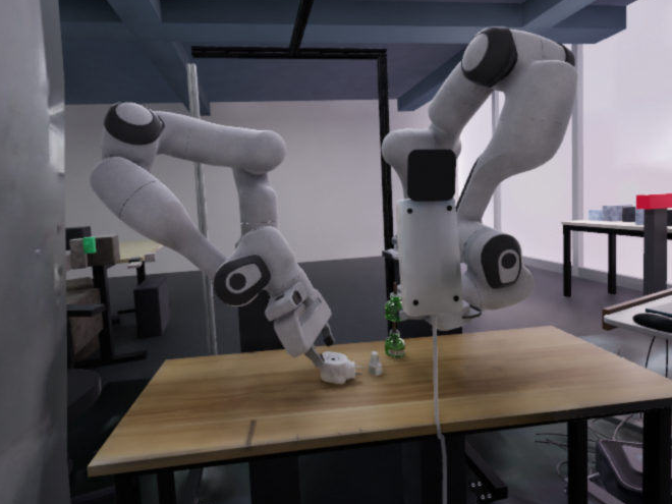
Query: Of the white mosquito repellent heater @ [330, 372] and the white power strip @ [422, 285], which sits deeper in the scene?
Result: white mosquito repellent heater
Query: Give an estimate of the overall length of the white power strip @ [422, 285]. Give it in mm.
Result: 173
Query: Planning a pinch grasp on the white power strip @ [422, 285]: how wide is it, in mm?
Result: 92
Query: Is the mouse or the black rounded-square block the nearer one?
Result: black rounded-square block
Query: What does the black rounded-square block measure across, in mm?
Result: 74
